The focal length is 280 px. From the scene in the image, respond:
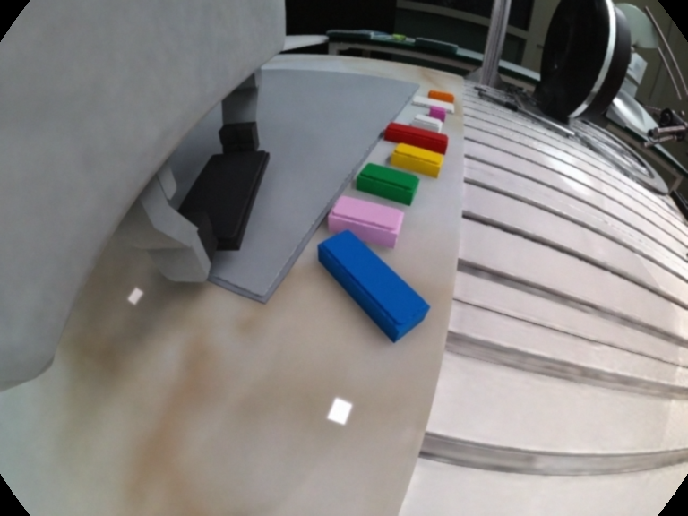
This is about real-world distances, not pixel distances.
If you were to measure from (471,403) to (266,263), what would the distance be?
95mm

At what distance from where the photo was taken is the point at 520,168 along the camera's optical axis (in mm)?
192

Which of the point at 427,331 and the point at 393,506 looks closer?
the point at 393,506

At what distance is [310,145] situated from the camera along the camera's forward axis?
0.184 metres

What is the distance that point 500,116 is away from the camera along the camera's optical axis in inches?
11.40

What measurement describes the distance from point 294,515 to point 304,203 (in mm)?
132

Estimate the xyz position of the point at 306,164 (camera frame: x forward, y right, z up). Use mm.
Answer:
(166, -23, 58)

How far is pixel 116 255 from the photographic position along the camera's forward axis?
117 mm

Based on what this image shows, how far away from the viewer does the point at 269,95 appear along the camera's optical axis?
27.5 centimetres

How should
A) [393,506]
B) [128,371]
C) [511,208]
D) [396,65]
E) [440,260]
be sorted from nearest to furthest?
[393,506] < [128,371] < [440,260] < [511,208] < [396,65]

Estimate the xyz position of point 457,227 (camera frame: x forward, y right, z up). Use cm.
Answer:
(13.6, 5.9, 1.6)

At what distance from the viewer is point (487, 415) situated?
0.077m

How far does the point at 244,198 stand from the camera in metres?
0.102

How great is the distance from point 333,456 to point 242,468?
0.093 ft

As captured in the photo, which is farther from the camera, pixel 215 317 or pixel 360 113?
pixel 360 113

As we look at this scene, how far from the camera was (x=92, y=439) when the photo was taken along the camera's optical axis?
0.190 feet

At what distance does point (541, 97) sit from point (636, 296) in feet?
1.339
